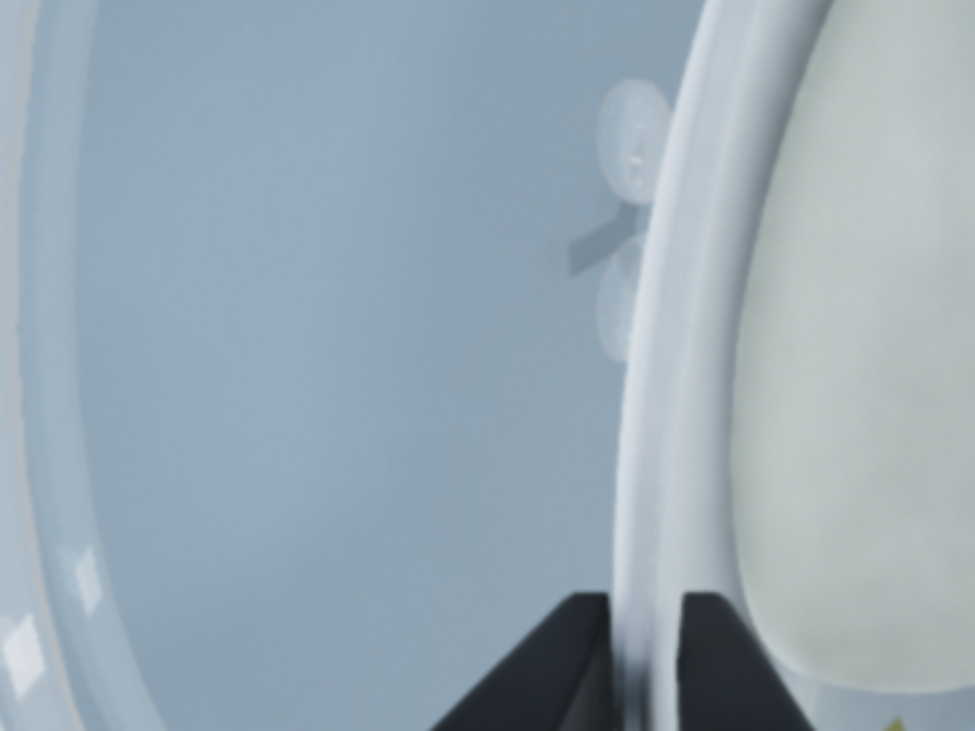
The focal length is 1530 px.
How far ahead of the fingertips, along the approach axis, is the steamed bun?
26 millimeters
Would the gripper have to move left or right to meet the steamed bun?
right
